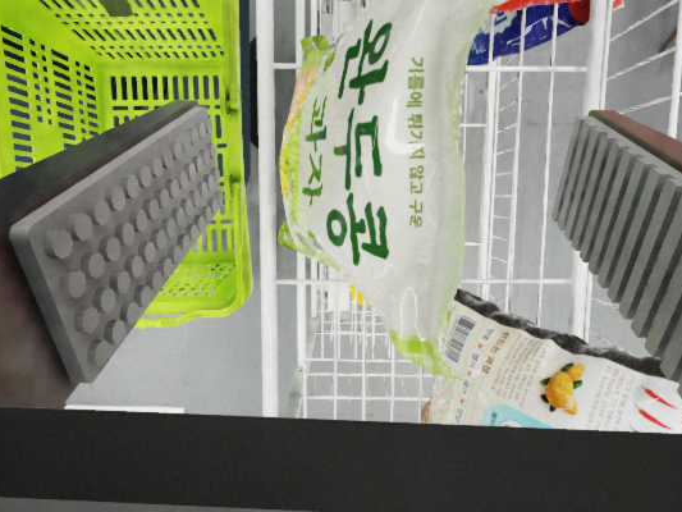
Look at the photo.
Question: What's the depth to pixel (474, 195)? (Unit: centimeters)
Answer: Depth: 124.3 centimeters.

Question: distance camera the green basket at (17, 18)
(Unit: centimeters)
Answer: Maybe 50.7 centimeters.

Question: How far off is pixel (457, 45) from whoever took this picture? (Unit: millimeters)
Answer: Somewhere near 154 millimeters.

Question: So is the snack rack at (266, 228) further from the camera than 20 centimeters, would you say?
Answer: yes

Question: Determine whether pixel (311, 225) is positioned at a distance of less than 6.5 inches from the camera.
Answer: no

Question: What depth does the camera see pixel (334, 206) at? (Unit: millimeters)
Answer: About 203 millimeters from the camera.

